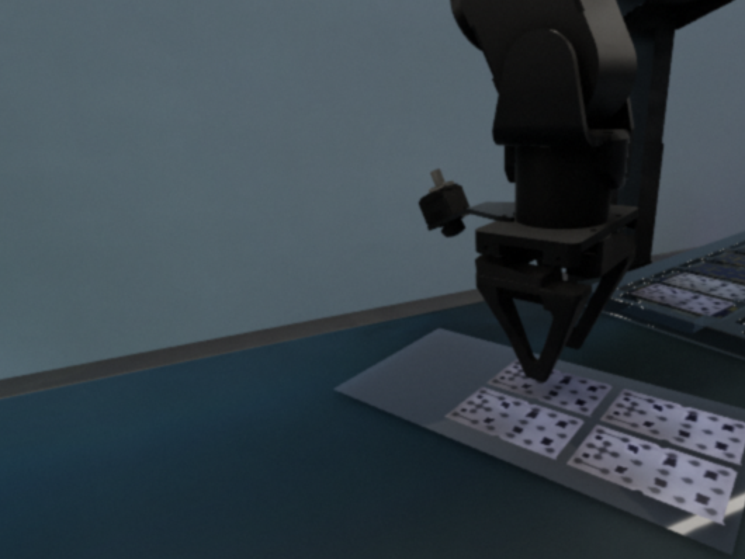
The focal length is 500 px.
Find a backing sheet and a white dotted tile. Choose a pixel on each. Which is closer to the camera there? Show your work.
Backing sheet: pixel (454, 358), depth: about 39.3 cm
White dotted tile: pixel (659, 294), depth: about 47.6 cm
Comparison: 39.3 < 47.6
Closer: backing sheet
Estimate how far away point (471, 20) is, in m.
0.267
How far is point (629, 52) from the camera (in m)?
0.268
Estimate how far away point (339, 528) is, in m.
0.242
